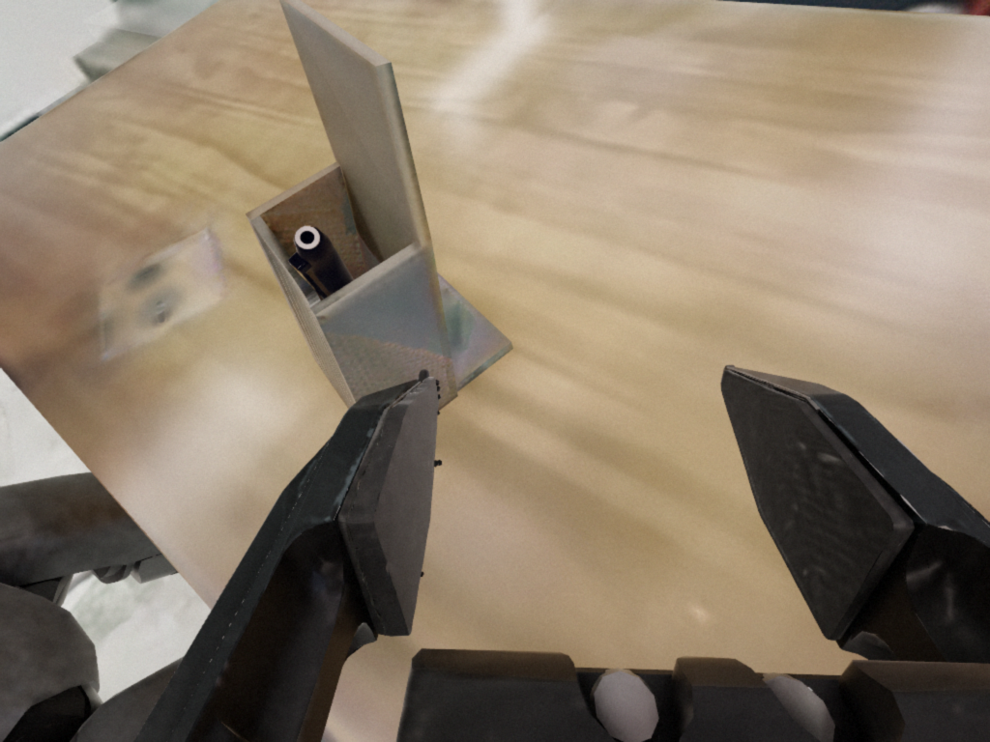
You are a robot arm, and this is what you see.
* **the pen located at (318, 258) left/right from fingers:** Left: 75 millimetres.
* **end effector lateral offset to point (96, 668):** Left: 283 millimetres.
* **forward distance from the jaw tips along the tool axis to the pen located at (318, 258):** 42 millimetres.
* **point (46, 525) lateral position vs fingertips:** Left: 367 millimetres.
